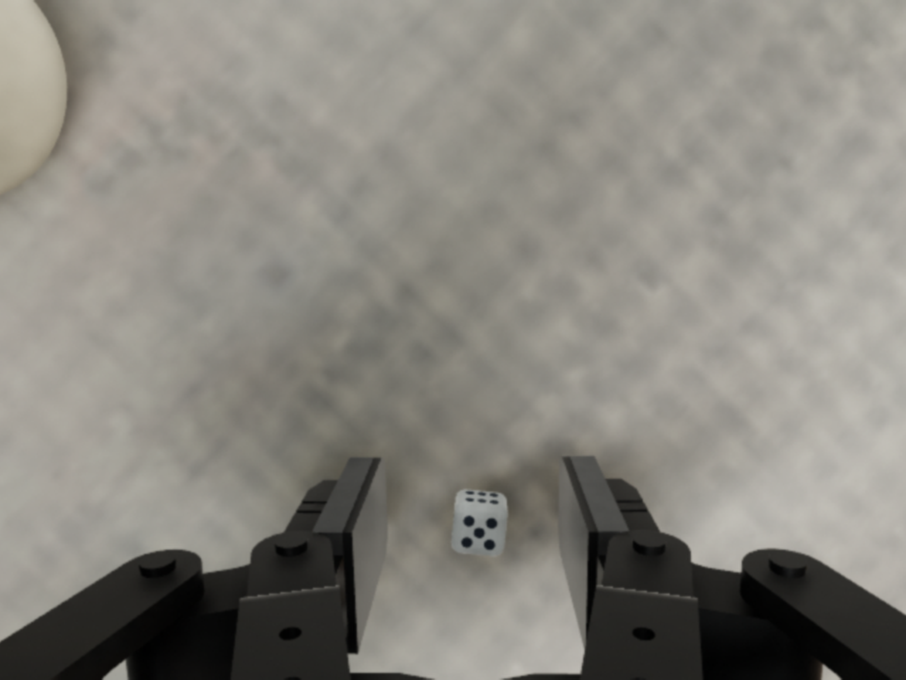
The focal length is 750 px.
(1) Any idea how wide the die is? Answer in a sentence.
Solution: The width of the die is 1.1 centimetres.
